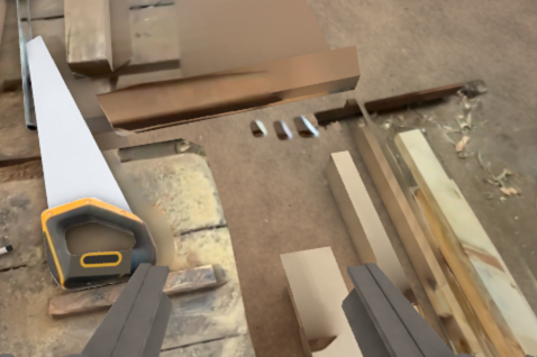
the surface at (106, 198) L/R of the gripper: Left.
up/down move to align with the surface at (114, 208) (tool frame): Down: 9cm.
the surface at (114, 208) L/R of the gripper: Left.
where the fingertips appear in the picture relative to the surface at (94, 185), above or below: Below.
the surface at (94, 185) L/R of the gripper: Left.
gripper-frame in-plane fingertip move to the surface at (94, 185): Left: 22cm; down: 8cm.
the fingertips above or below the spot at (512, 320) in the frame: Above.
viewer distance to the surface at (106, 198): 53cm.
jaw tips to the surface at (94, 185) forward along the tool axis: 38cm.
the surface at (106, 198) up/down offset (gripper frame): Down: 9cm.
